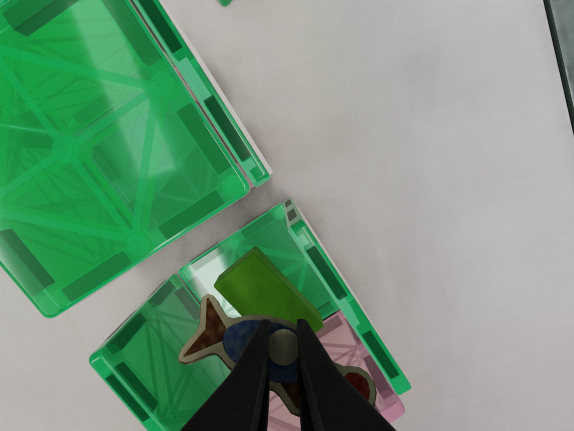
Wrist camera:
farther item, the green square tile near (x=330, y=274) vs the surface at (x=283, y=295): The surface at (x=283, y=295).
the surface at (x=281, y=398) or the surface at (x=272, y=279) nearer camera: The surface at (x=281, y=398).
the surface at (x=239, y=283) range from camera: 0.157 meters.
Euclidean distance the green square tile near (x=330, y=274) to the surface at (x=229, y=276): 0.077 meters.
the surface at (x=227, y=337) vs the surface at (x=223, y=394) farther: The surface at (x=227, y=337).
